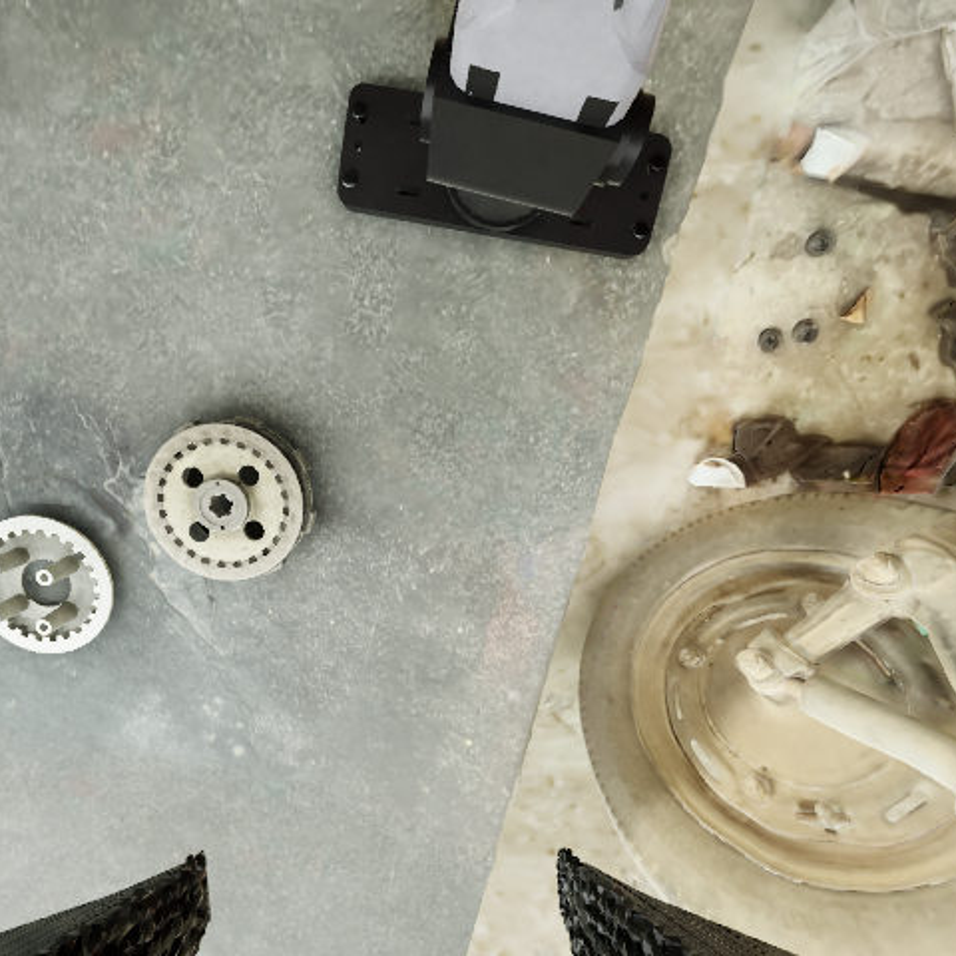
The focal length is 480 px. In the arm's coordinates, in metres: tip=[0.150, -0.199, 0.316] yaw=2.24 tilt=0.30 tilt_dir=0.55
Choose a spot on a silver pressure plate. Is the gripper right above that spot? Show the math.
Silver pressure plate: at (78, 624)
Going straight down, the gripper lands at: (413, 560)
Gap right in the image ≈ -0.261 m
Gap up in the image ≈ -0.055 m
Image right, in the arm's axes = (cos(yaw), sin(yaw)) = (cos(2.24), sin(2.24)) = (-0.620, 0.784)
Image up, in the arm's axes = (-sin(yaw), cos(yaw)) = (-0.784, -0.620)
Move = gap right × image right + gap up × image up = -0.261 × (-0.620, 0.784) + (-0.055) × (-0.784, -0.620) = (0.205, -0.171) m
New position = tip + move = (0.150, -0.199) + (0.205, -0.171) = (0.355, -0.370) m
Length of the move = √(0.205² + (-0.171)²) = 0.267 m
Lined up (within 0.02 m)? 0.267 ≥ 0.02, so no
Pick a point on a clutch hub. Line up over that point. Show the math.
Clutch hub: at (220, 480)
Going straight down, the gripper lands at: (413, 560)
Gap right in the image ≈ -0.128 m
Gap up in the image ≈ 0.066 m
Image right, in the arm's axes = (cos(yaw), sin(yaw)) = (cos(2.24), sin(2.24)) = (-0.620, 0.784)
Image up, in the arm's axes = (-sin(yaw), cos(yaw)) = (-0.784, -0.620)
Move = gap right × image right + gap up × image up = -0.128 × (-0.620, 0.784) + 0.066 × (-0.784, -0.620) = (0.028, -0.141) m
New position = tip + move = (0.150, -0.199) + (0.028, -0.141) = (0.178, -0.340) m
Length of the move = √(0.028² + (-0.141)²) = 0.144 m
Lined up already (within 0.02 m)? 0.144 ≥ 0.02, so no
